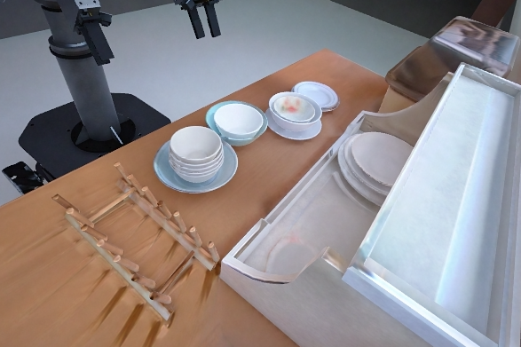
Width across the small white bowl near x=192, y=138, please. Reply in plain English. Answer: 96 millimeters
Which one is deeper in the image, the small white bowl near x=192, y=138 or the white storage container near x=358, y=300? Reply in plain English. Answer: The small white bowl is further.
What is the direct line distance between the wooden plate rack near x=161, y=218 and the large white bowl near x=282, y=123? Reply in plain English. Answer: My estimate is 365 millimeters.
